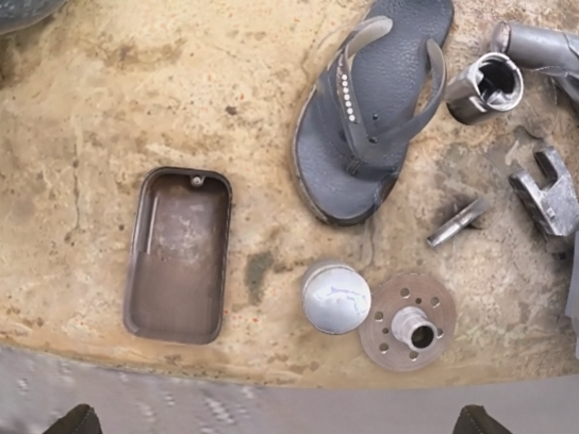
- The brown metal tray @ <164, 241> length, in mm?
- About 171 millimeters
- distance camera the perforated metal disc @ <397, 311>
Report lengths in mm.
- About 408 millimeters
